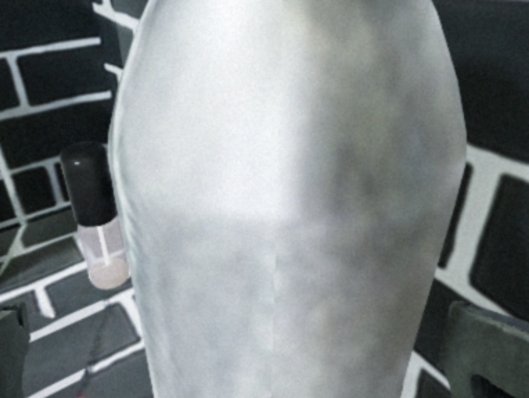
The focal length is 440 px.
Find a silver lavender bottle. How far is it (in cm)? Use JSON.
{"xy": [308, 303], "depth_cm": 6.2}
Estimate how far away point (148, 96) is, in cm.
6.2
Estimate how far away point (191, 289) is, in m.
0.07
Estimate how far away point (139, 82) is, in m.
0.06
